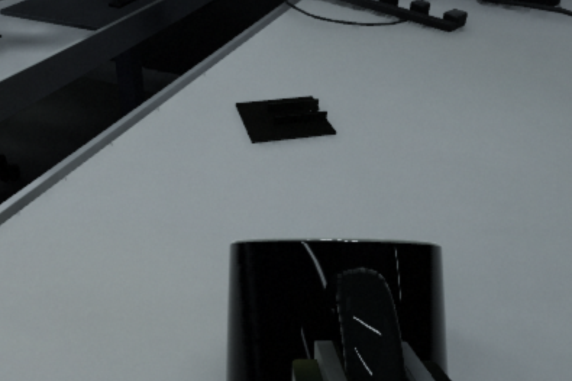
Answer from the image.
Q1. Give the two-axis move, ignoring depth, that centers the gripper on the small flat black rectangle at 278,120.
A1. left by 0.3 cm / up by 7.1 cm

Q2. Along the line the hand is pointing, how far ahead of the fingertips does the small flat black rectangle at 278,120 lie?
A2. 34.1 cm

